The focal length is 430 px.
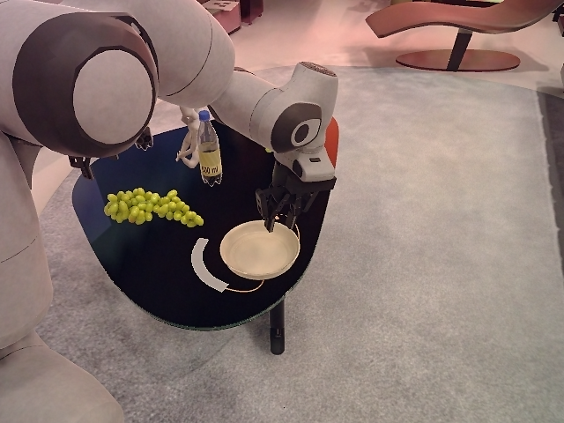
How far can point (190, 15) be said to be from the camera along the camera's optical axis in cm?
40.7

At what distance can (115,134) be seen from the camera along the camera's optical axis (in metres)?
0.311

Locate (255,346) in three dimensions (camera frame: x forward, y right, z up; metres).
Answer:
(1.301, -0.082, -0.414)

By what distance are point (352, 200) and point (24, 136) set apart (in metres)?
1.637

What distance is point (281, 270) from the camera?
0.991 metres

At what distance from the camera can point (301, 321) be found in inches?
54.07

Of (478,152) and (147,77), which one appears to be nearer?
(147,77)

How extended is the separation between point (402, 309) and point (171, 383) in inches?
29.82

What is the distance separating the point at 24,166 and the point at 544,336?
4.843ft

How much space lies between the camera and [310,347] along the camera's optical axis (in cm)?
129.7

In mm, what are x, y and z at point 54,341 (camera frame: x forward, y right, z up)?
(1322, -708, -404)

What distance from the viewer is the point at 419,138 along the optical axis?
2.304 meters

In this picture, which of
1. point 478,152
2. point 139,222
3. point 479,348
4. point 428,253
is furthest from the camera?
point 478,152

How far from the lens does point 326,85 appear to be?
0.688m

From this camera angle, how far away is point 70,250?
1.640m

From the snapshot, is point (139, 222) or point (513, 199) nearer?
point (139, 222)

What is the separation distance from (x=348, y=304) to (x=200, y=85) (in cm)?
111.4
